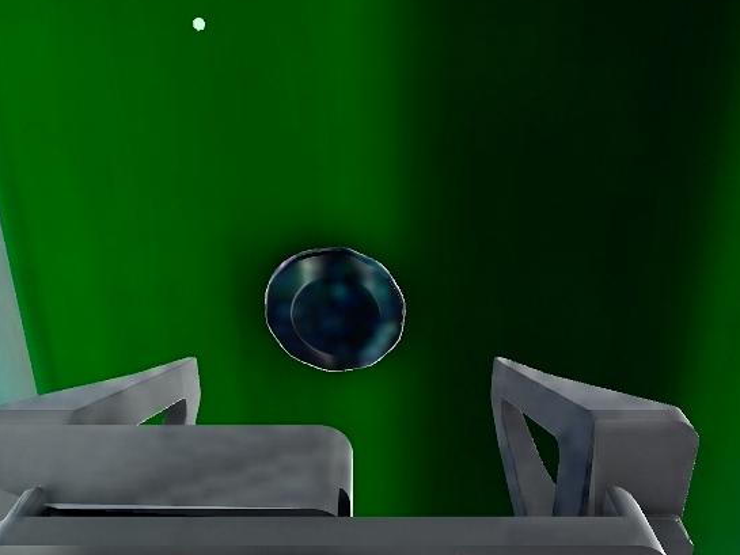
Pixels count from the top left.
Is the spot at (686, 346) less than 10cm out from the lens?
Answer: no
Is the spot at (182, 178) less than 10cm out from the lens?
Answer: no
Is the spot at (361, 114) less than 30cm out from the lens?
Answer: yes
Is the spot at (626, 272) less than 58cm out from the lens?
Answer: yes
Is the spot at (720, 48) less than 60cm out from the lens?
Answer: yes
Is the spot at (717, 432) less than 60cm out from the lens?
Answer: yes
